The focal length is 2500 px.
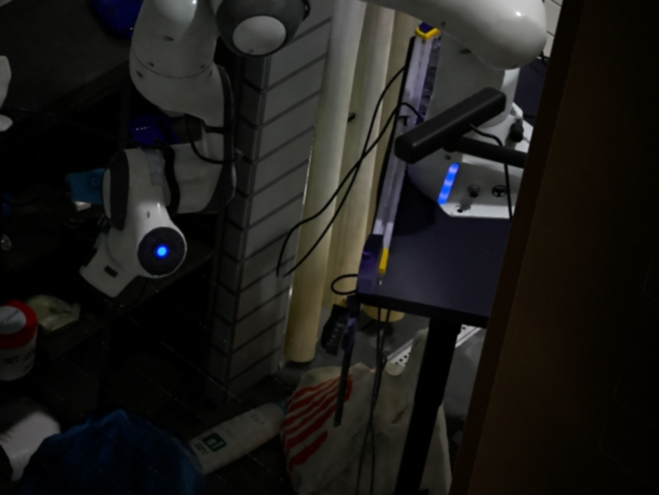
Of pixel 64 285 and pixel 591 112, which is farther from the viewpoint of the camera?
pixel 64 285

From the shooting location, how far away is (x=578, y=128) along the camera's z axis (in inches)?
97.67

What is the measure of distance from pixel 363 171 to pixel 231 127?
89.7 cm

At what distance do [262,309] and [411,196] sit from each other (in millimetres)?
919

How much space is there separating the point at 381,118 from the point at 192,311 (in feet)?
1.537

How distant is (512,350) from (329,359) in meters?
1.851

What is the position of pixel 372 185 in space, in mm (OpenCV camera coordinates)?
(76, -109, 4445)

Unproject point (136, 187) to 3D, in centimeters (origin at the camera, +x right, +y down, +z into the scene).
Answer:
(-26.4, -8.2, 342.6)

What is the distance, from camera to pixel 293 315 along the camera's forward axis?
443.1cm

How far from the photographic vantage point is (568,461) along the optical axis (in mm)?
2730

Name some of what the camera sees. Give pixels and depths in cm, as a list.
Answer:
- white squeeze tube (257,427): 434.8 cm

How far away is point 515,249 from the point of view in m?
2.699

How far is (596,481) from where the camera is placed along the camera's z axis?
2.714m

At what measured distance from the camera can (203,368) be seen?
4384 mm

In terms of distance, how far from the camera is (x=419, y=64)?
3659 mm

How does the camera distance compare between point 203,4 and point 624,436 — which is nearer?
point 624,436

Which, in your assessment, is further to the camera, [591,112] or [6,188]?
[6,188]

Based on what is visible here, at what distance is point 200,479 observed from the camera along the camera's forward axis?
4.076m
